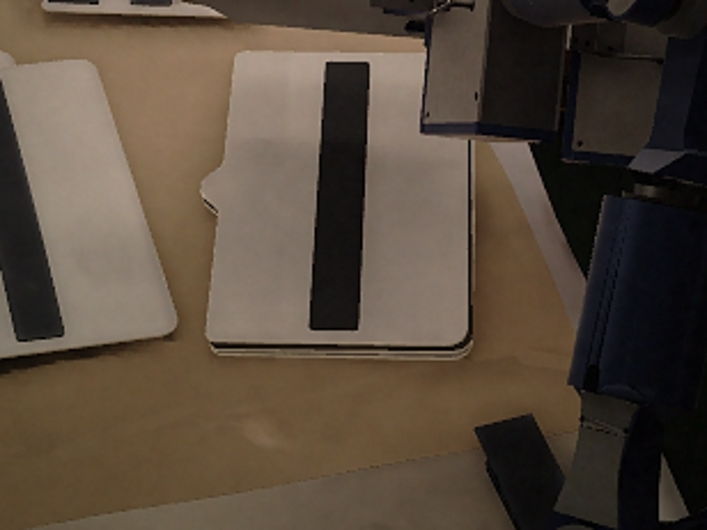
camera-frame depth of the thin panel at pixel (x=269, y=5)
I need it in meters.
1.57

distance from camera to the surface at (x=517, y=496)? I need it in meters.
1.49

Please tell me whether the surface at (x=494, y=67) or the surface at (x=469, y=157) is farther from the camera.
surface at (x=469, y=157)

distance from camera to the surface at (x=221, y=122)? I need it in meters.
1.75

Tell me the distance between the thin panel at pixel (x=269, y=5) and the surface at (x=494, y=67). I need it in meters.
0.31

